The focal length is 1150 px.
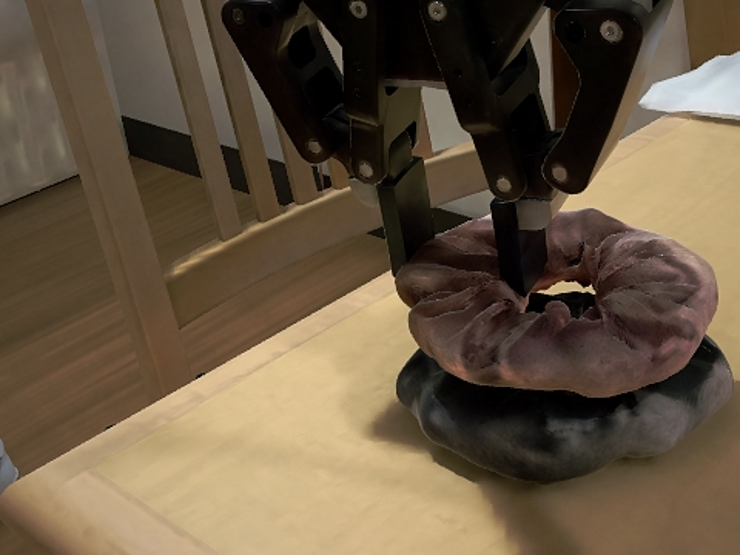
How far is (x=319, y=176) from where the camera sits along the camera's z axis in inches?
91.33

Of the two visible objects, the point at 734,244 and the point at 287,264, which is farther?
the point at 287,264

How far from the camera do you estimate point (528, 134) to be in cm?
35.7

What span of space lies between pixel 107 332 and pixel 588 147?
1851mm

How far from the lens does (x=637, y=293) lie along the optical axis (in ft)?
1.11

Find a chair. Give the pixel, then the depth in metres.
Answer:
(82, 113), 0.900 metres

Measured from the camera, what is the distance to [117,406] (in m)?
1.86

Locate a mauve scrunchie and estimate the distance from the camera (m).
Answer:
[626,339], 0.328 m

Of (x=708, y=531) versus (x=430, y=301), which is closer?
(x=708, y=531)

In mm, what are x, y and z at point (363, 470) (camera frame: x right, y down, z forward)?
(-2, 61, 363)

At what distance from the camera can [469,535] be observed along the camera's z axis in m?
0.33

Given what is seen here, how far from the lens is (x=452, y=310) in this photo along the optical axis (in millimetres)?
351

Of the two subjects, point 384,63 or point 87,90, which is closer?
point 384,63

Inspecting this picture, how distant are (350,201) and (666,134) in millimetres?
556

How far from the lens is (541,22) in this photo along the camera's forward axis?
1.80 metres

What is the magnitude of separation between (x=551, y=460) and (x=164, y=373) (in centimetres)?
68.7

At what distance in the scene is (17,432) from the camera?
1.82m

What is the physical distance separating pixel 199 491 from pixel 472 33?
16.4 cm

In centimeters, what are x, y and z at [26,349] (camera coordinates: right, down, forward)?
(-61.7, 12.9, 206.4)
